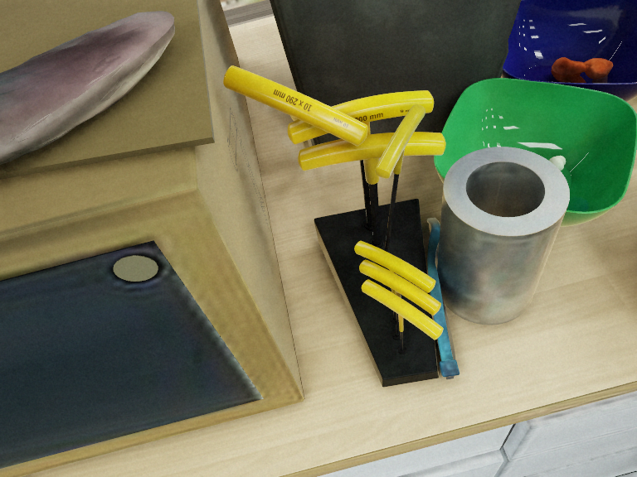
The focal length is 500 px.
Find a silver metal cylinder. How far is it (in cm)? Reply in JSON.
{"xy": [498, 253], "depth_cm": 41.4}
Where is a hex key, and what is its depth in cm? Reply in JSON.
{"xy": [326, 113], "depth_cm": 40.5}
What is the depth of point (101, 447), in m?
0.48
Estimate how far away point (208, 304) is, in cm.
32.6
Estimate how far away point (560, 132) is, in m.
0.62
